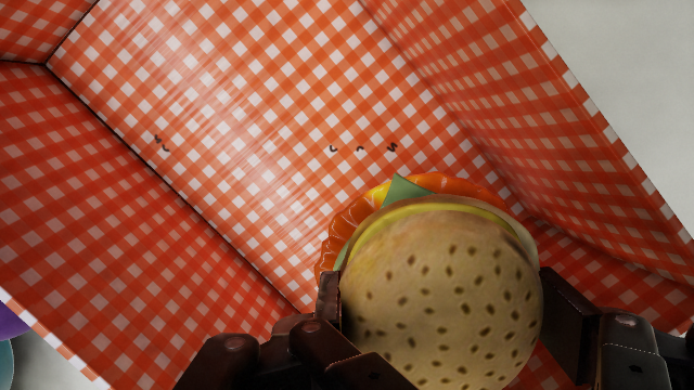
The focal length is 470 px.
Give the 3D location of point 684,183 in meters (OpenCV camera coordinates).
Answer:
(0.178, -0.006, 0.245)

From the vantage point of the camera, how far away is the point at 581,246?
0.201 m

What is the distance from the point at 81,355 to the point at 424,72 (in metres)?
0.175

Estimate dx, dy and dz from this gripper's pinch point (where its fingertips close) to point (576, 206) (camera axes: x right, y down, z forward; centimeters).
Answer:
(5.9, -2.9, 1.2)

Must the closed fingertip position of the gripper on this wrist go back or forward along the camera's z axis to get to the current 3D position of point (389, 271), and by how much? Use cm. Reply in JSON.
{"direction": "back", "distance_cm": 3.7}

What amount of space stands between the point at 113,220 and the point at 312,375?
0.130m

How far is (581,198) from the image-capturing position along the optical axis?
0.570ft

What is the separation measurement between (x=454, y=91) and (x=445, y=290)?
0.329ft

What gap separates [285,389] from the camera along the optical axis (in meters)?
0.103

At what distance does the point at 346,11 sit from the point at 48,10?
12.5 centimetres

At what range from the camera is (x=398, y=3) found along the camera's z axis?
0.584ft

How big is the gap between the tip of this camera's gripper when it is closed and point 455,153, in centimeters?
8.5

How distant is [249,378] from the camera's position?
0.107 metres

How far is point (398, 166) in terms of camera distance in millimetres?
230

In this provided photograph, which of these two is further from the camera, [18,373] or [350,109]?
[18,373]

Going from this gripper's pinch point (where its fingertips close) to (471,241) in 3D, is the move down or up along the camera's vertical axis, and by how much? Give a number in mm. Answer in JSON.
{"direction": "up", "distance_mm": 20}

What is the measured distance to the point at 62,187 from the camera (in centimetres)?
18.4

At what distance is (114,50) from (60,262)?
3.98 inches

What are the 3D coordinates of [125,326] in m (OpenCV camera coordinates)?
(-0.081, 0.048, 0.170)

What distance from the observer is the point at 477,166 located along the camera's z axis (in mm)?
232

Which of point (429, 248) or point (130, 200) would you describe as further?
point (130, 200)

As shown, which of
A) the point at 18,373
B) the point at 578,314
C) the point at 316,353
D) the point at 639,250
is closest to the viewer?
the point at 316,353

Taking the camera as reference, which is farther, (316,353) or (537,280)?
(537,280)

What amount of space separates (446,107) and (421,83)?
1.7cm

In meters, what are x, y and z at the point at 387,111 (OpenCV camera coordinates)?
(0.020, -0.041, 0.225)

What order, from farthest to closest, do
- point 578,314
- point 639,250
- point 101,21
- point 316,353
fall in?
point 101,21 → point 639,250 → point 578,314 → point 316,353

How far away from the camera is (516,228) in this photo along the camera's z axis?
0.502 ft
